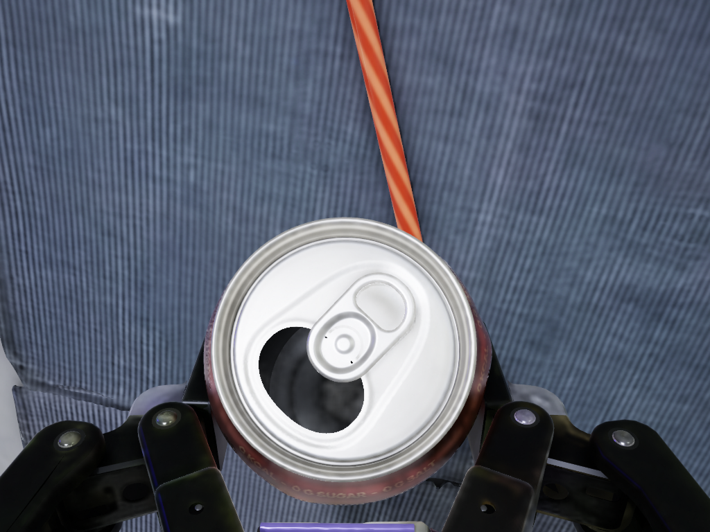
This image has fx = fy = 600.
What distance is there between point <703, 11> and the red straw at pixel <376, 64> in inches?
Roughly 4.2in in a straight line.
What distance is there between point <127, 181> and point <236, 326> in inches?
Roughly 6.0in in a straight line.
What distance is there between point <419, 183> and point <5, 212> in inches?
Roughly 7.3in in a straight line.
